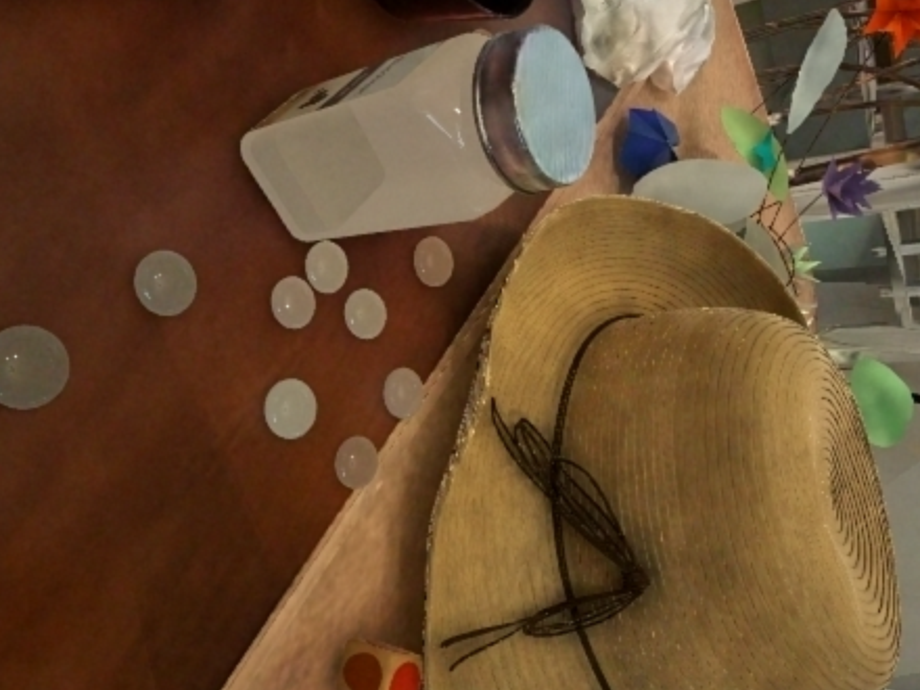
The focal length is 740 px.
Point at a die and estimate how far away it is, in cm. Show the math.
Location: (381, 676)
Opposite edges: (340, 668), (419, 686)
Apparent size = sqrt((419 - 340)^2 + (686 - 668)^2) = 81 px
Actual size: about 2.9 cm
Distance from the camera = focal length * actual size / apparent size = 740 * 2.9 / 81 = 26.5 cm
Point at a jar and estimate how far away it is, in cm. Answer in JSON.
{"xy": [379, 178], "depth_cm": 21.6}
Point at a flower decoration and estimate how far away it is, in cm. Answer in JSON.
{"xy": [663, 182], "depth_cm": 43.2}
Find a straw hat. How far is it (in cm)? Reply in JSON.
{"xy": [622, 454], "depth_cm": 29.9}
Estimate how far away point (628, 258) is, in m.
0.386
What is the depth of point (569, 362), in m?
0.347
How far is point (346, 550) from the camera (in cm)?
27.6
